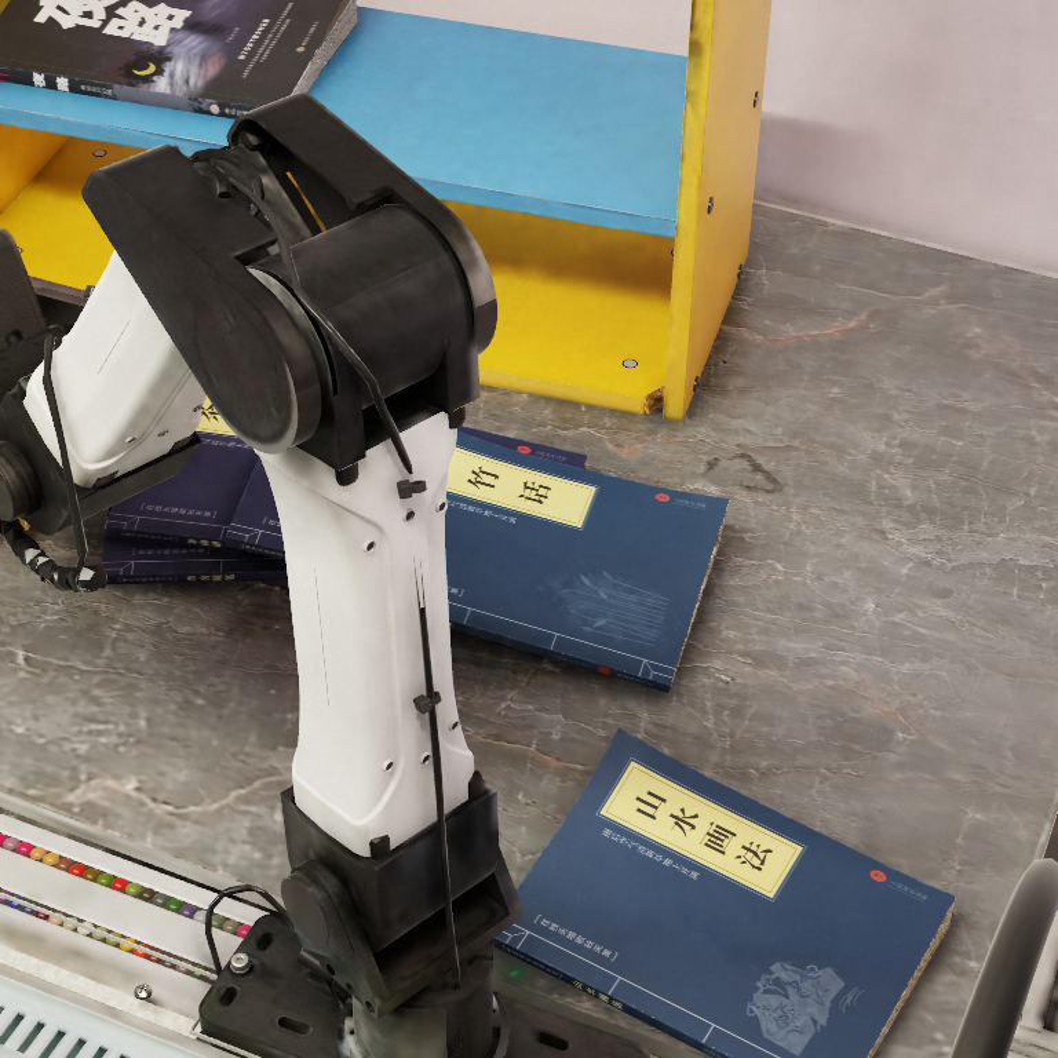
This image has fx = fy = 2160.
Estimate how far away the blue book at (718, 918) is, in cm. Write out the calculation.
Actual span ~ 18.5 cm
Edges: (553, 836), (899, 1009)
Span in pixels = sqrt((899 - 553)**2 + (1009 - 836)**2) = 387 px
Distance from the camera = focal length * actual span / span in pixels = 2160 * 18.5 / 387 = 103.3 cm
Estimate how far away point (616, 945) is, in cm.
101.3
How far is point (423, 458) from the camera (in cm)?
78.2
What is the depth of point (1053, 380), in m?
1.388
